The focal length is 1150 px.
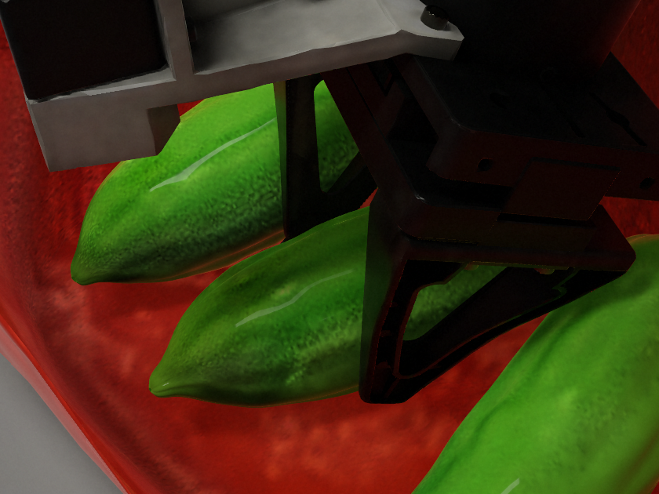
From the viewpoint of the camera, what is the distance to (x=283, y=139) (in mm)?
322

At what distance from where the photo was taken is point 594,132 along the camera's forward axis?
0.243 metres

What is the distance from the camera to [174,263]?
34.9 cm

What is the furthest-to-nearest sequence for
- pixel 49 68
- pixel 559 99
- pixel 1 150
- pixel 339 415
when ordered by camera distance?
1. pixel 1 150
2. pixel 339 415
3. pixel 559 99
4. pixel 49 68

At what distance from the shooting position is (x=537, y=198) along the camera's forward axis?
0.797ft

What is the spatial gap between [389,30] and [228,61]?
0.110 ft

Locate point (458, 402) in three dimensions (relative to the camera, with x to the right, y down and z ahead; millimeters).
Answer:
(36, 43, 321)

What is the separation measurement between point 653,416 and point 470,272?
0.208ft

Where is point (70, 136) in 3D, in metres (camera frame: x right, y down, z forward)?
(-0.054, -0.023, 0.239)

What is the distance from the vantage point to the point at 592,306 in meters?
0.279

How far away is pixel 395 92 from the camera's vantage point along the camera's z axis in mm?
243

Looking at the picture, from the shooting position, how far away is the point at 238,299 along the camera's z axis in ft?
1.010

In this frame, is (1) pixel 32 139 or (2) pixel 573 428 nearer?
(2) pixel 573 428

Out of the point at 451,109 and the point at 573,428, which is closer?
the point at 451,109

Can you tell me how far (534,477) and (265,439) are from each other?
0.097 metres

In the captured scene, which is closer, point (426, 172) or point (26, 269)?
point (426, 172)

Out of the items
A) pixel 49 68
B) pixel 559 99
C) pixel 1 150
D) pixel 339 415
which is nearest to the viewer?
pixel 49 68

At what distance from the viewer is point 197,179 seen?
0.342 m

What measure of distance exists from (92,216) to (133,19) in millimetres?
133

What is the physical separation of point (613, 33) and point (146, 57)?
10.2cm

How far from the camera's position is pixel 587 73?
258 mm

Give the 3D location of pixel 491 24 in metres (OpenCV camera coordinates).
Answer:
(0.034, -0.047, 0.242)

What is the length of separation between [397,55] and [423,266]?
0.155 feet
